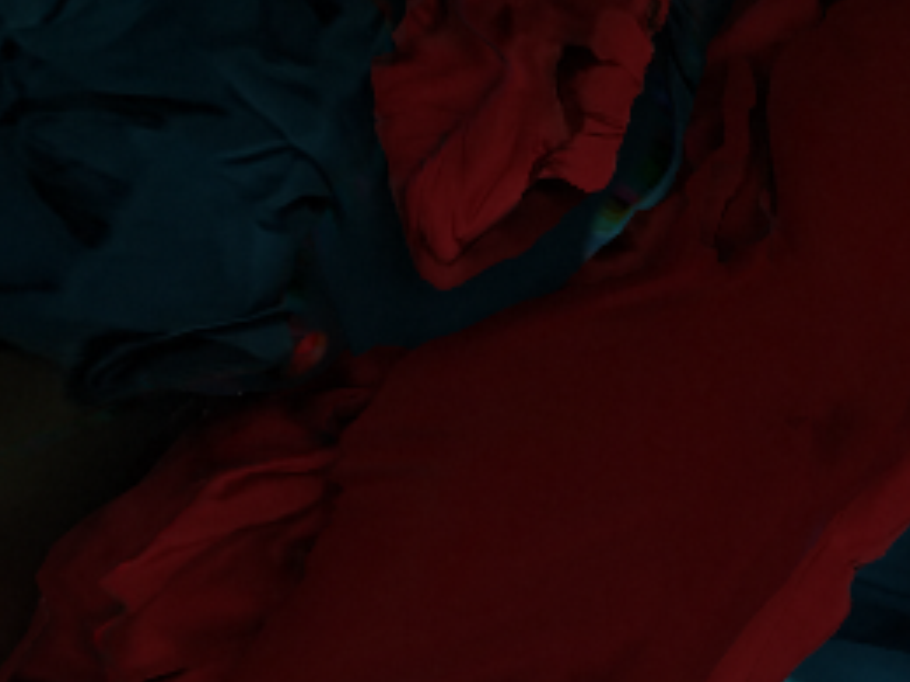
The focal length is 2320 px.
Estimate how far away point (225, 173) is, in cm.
84.2
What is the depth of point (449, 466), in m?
0.833
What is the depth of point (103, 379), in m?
0.870
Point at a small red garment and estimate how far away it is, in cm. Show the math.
Location: (498, 1)
Endpoints: (406, 9), (626, 130)
Size in the image = √((626 - 406)² + (130 - 9)²) = 251 px
Actual size ≈ 9.5 cm
Distance from the camera = focal length × actual size / size in the image = 2320 × 9.5 / 251 = 87.8 cm
